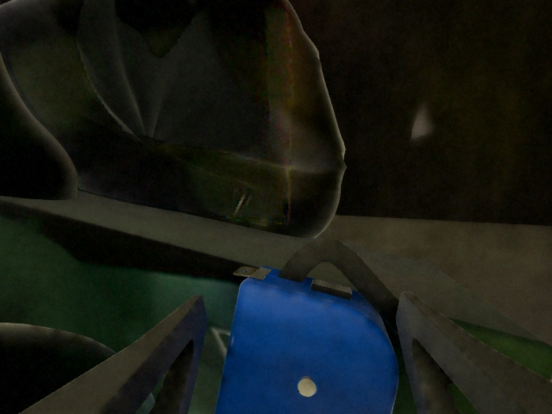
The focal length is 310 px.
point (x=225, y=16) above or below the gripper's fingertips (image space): above
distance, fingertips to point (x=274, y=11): 14.5 centimetres
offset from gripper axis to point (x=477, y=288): right: 16.0 centimetres and down: 10.4 centimetres
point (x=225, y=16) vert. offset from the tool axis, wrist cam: up: 9.7 centimetres
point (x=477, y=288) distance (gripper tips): 23.3 centimetres
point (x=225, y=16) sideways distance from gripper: left: 4.0 centimetres
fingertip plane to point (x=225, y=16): 10.4 centimetres
